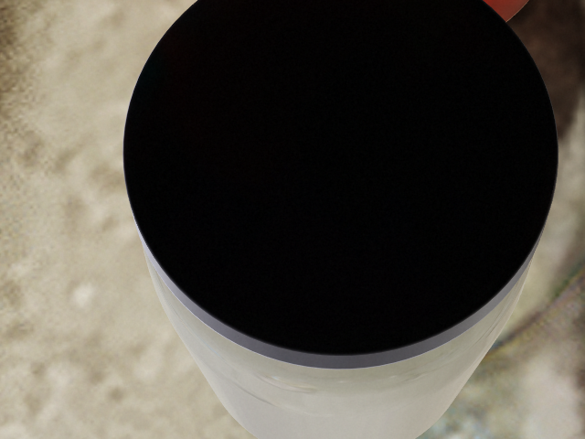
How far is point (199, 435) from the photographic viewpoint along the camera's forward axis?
0.652 m

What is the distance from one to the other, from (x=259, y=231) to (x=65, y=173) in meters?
0.214

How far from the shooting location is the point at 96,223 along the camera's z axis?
0.680 meters

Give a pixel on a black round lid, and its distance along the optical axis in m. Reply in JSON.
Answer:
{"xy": [390, 225], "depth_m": 0.488}

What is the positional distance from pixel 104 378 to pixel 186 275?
185 millimetres

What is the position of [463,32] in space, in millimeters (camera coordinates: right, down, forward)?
(46, -50, 507)

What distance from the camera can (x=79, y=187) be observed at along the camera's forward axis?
0.685 metres

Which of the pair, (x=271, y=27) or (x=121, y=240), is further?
(x=121, y=240)

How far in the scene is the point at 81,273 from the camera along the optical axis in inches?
26.54

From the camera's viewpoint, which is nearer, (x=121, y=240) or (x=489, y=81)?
(x=489, y=81)

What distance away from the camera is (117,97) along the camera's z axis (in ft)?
2.287

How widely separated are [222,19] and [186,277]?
73 mm

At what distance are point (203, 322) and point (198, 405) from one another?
0.165m

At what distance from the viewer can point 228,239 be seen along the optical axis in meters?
0.487

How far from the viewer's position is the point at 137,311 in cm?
66.9

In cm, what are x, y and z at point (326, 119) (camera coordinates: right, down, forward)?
(0.9, -2.6, 49.8)

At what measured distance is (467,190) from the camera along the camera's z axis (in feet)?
1.611
